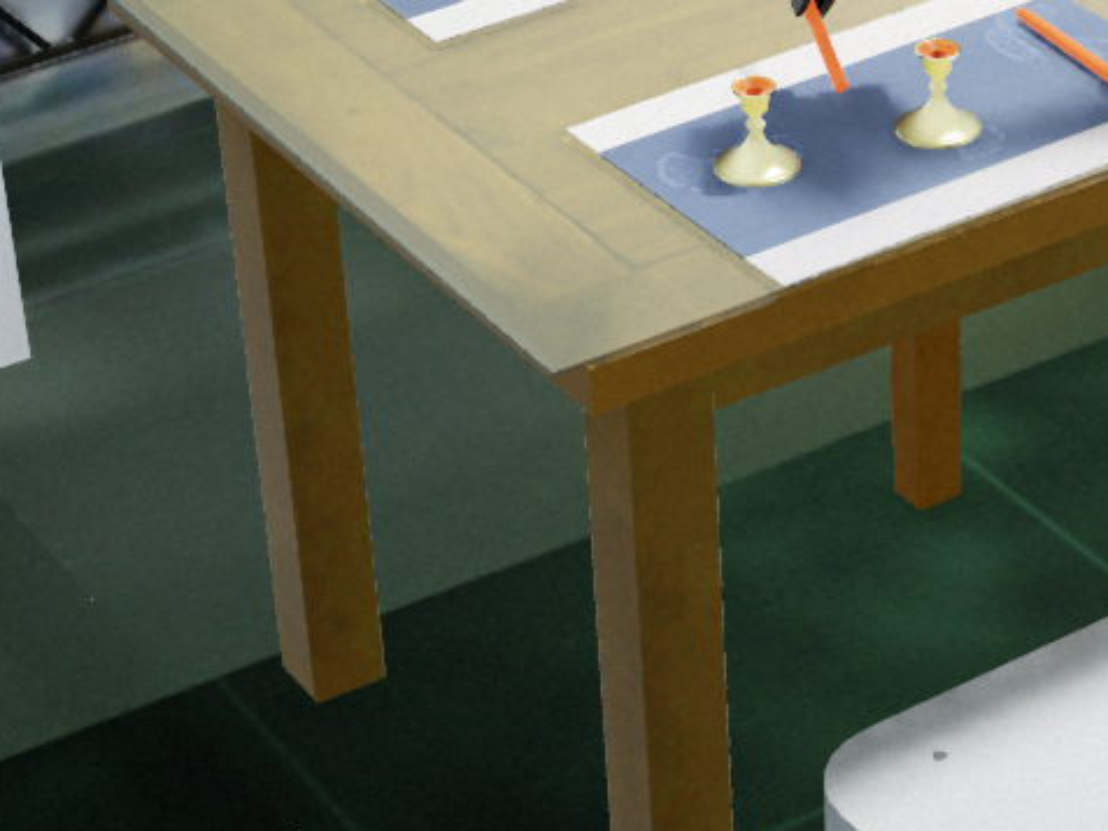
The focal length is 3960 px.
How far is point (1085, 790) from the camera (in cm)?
307.1
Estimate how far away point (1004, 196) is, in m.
2.990
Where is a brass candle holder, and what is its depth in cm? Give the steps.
Position in the image: (736, 168)
Edge pixels: (757, 74), (757, 188)
Size in pixels = 188 − 74 = 114 px
Physical size ≈ 8.7 cm
Depth = focal length × physical size / size in pixels = 3960 × 8.7 / 114 = 302.2 cm
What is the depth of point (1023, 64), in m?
3.169
